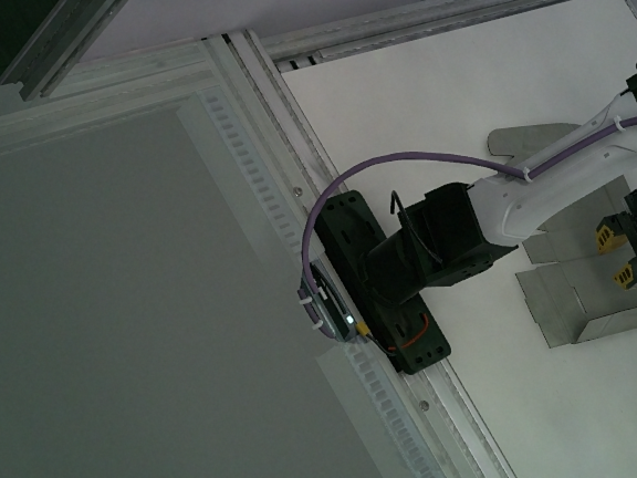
### Is the point at (629, 121) more than 2 meters from where the picture was taken? Return a boolean.
False

### Find the distance between the point at (567, 151) and the camera. I need it in meters. Digits only.
1.33

### How much greater is the camera distance to the point at (618, 40) than to the point at (441, 145), in meters? Digits only.
0.33

### the point at (483, 235) or the point at (364, 137) nearer to camera
point at (483, 235)

